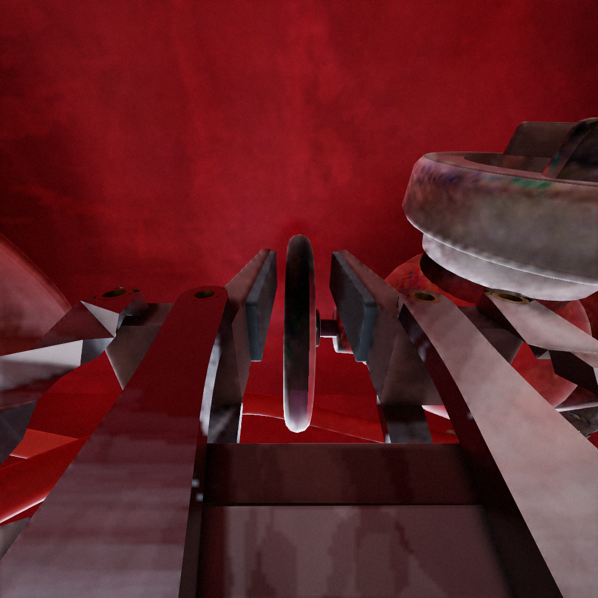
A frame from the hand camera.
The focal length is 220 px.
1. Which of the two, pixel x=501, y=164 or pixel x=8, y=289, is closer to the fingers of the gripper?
Pixel x=501, y=164.
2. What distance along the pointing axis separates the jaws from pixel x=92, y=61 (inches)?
4.3 inches.
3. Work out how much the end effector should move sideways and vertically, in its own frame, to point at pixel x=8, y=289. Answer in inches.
Left: 8.7 inches, then down: 1.2 inches.
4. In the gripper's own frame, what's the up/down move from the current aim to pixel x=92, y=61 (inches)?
Up: 4.8 inches.
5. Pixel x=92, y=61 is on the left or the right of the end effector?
Left.
